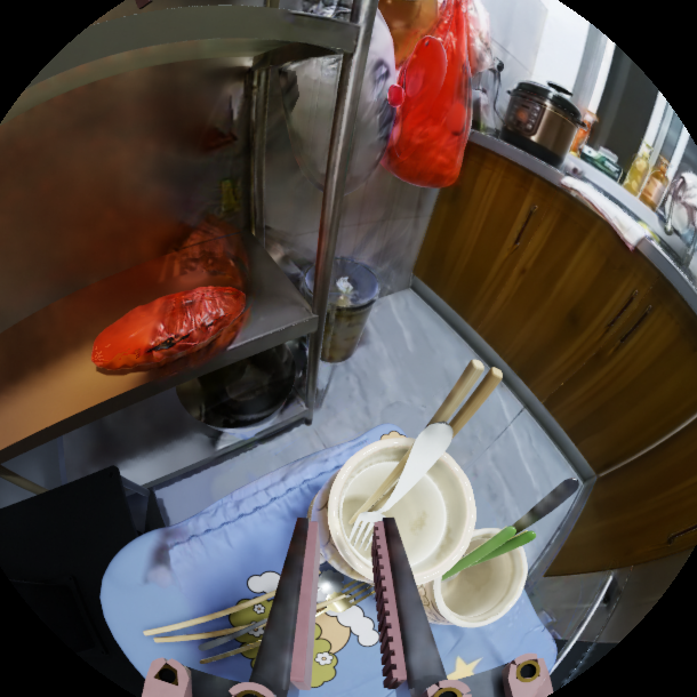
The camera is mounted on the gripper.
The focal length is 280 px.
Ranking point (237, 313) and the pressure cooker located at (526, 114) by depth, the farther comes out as the pressure cooker located at (526, 114).
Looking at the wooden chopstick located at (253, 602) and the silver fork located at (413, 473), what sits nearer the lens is the silver fork.
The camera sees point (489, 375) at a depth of 0.11 m.
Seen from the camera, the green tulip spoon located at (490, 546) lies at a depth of 0.14 m.
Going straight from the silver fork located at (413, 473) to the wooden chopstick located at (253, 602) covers 0.22 m.
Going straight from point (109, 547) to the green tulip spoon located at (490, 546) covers 0.61 m.
